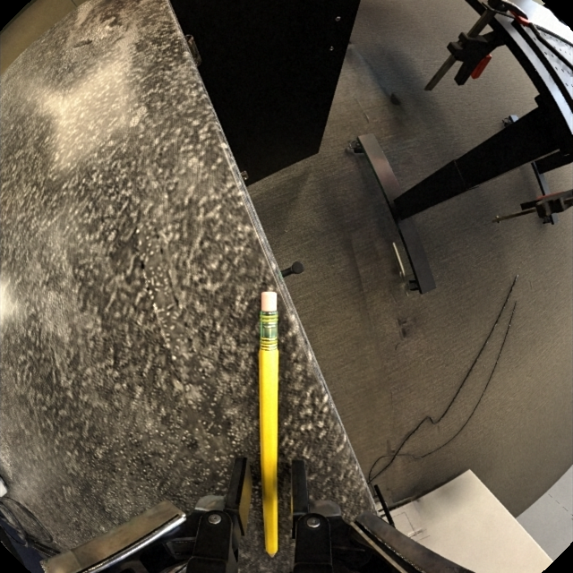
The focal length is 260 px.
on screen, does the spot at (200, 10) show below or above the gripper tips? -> Above.
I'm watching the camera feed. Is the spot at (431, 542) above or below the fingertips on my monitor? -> Below.
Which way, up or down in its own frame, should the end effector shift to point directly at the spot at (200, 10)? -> Up.
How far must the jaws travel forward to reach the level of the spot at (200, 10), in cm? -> 8.4 centimeters.
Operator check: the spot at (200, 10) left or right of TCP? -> Left.
